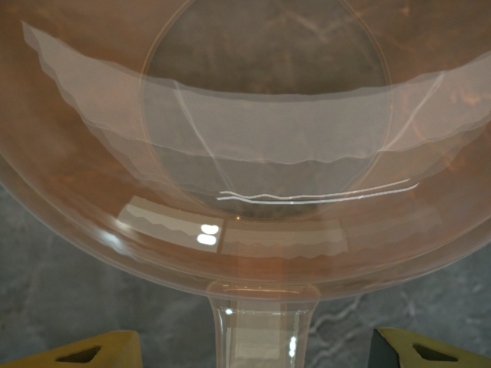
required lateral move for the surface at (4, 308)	Left
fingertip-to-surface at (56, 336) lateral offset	Left: 5 cm
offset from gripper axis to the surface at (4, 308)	Left: 7 cm, down: 2 cm
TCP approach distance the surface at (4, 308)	3 cm
